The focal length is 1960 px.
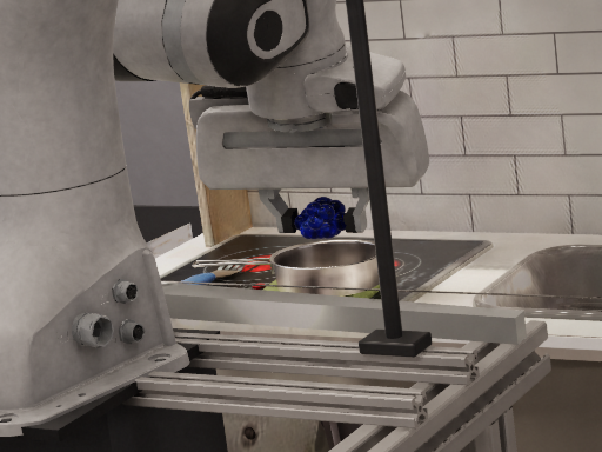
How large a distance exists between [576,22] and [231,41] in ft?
1.262

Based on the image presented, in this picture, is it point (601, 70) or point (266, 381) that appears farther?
point (601, 70)

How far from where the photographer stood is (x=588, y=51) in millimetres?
1746

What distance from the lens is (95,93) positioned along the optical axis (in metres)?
1.365

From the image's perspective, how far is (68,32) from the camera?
132.7 centimetres

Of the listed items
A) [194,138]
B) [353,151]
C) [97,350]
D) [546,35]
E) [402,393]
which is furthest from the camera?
[194,138]

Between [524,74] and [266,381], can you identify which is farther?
[524,74]

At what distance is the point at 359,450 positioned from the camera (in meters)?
1.256

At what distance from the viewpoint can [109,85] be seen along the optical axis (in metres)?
1.382

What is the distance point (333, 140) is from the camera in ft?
5.398

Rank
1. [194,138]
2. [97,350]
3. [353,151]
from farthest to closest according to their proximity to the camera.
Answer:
[194,138] > [353,151] > [97,350]

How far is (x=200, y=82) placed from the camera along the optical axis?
5.085 feet

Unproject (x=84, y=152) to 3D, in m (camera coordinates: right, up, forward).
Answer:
(-0.151, 0.051, 1.365)

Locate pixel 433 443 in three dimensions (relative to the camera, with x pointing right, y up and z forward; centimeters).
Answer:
(8.8, -14.4, 130.5)

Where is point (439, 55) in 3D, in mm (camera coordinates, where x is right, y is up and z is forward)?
(128, 158, 1821)

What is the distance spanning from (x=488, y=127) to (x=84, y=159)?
55.7cm

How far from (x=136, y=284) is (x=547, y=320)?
360 mm

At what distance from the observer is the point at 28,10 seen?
1.309 meters

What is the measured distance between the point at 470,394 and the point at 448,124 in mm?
548

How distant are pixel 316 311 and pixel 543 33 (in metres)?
0.419

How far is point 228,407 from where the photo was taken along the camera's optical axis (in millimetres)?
1330

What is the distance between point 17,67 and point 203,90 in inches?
14.17

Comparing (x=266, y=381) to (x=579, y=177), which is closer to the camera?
(x=266, y=381)
